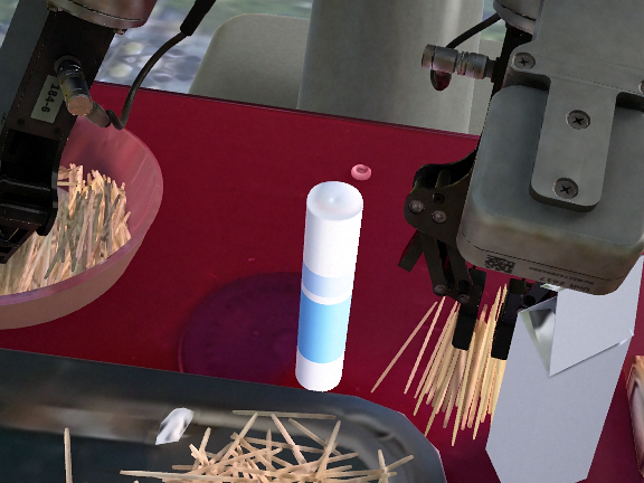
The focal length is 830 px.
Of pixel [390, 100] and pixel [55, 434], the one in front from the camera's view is pixel [55, 434].
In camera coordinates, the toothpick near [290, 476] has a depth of 32.3 centimetres.
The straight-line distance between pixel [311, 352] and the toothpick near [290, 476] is 5.3 centimetres.
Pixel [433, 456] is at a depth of 33.5 centimetres.
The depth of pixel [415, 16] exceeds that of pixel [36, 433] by 41.1 centimetres.
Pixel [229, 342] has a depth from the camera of 38.3 centimetres.
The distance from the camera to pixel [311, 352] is 35.0 centimetres.
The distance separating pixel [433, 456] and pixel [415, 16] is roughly 51.1 centimetres.
